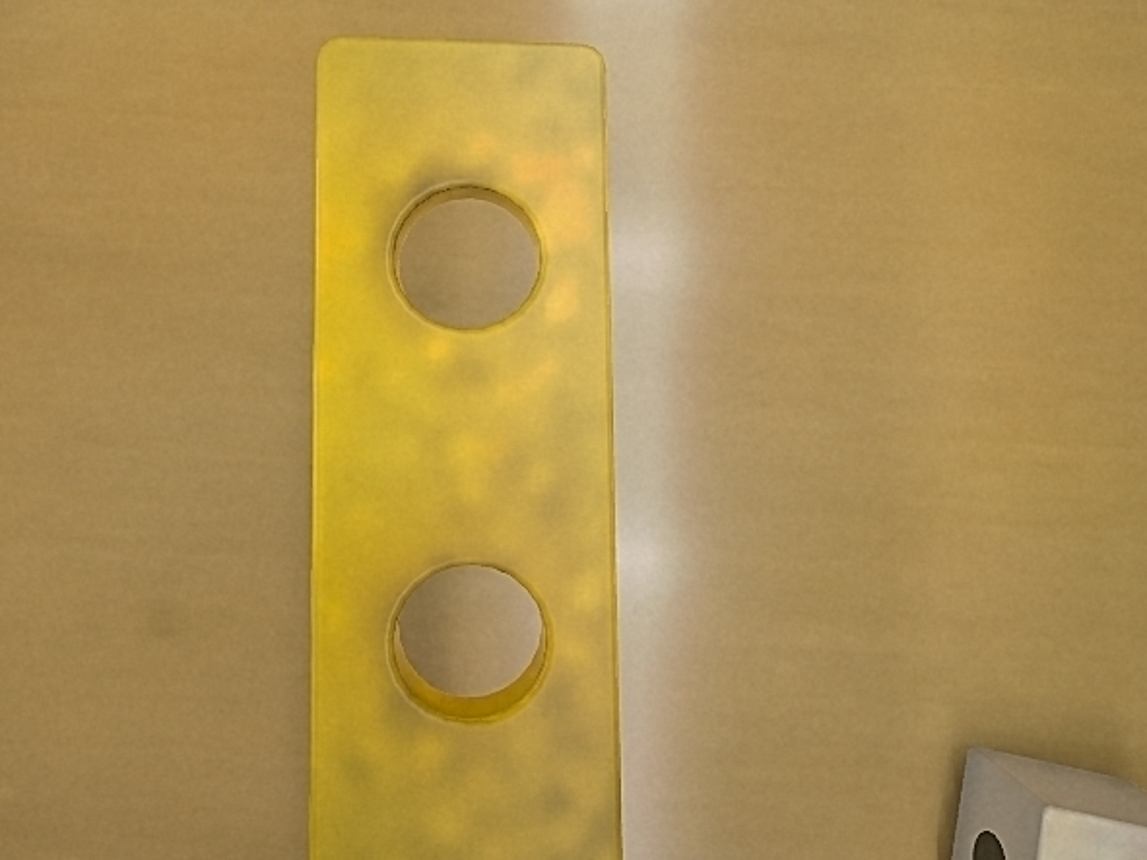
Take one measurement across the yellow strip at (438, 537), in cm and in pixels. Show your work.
Actual span ~ 2.3 cm
Endpoints: (312, 537), (614, 537)
Apparent span = 614 - 312 = 302 px
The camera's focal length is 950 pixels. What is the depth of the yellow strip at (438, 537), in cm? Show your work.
Distance from the camera = focal length * actual span / apparent span = 950 * 2.3 / 302 = 7.2 cm
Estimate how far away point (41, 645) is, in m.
0.176
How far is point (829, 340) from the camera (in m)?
0.181
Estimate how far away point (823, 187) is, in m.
0.183
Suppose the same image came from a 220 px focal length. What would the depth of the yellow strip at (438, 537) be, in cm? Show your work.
Distance from the camera = focal length * actual span / apparent span = 220 * 2.3 / 302 = 1.7 cm
